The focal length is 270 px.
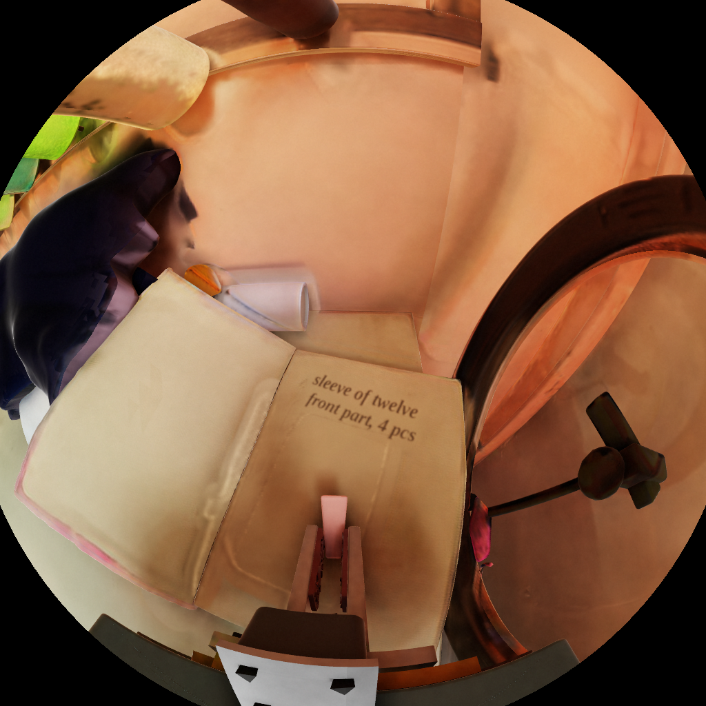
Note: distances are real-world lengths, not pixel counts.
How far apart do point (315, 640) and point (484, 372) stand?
0.20m

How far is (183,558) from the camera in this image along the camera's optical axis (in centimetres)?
10.1

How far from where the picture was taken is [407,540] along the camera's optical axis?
0.404 ft

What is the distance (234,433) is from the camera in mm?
161

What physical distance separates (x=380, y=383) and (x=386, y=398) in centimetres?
1.3

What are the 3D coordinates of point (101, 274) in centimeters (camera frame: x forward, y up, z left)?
(11.8, 5.4, 17.3)

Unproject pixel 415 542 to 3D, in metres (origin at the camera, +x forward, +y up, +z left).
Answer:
(0.122, -0.109, -0.036)

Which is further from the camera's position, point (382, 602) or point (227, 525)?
point (227, 525)

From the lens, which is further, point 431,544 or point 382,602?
point 431,544

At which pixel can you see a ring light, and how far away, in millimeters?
[553, 269], 127 millimeters

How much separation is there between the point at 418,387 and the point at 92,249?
0.867 feet

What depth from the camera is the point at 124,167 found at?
0.11m

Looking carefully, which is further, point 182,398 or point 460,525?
point 182,398

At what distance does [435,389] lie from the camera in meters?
0.19

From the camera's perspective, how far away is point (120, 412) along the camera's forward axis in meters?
0.12

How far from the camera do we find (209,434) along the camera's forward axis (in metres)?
0.15

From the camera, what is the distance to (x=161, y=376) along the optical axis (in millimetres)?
152

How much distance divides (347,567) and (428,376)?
0.15 m
